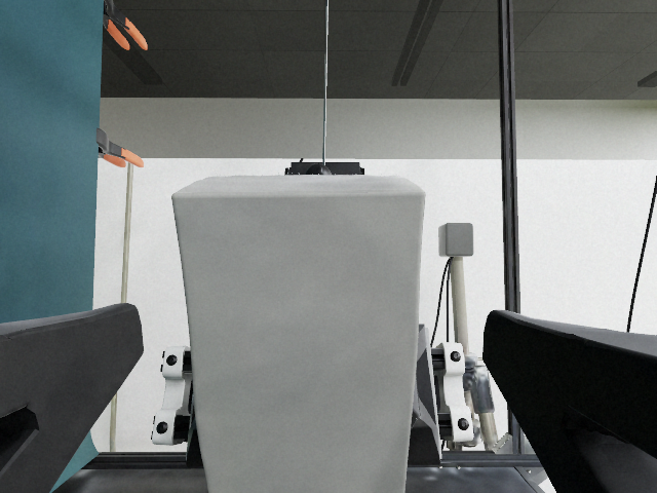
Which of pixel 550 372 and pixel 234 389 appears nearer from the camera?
pixel 550 372

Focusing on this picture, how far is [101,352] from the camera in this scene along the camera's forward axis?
0.070 meters

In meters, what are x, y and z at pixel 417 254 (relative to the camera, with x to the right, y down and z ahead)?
(0.021, 0.002, 0.096)

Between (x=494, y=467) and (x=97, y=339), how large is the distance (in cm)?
77.8

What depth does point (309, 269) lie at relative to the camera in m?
0.097

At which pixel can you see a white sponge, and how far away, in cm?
[310, 370], 10.6 cm

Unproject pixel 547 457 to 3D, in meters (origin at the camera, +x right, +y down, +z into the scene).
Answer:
(0.033, 0.032, 0.062)

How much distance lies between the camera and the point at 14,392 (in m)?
0.053

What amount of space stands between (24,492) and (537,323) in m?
0.079

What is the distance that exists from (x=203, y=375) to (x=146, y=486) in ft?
2.177

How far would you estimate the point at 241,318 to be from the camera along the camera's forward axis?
0.101 metres

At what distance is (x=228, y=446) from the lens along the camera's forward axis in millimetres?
113

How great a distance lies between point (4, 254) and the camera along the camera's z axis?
0.512 meters

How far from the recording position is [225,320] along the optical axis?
101mm

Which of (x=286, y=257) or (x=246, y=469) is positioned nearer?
(x=286, y=257)

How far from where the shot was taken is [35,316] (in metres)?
0.566

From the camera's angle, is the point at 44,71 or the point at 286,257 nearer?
the point at 286,257

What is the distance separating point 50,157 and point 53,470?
668 millimetres
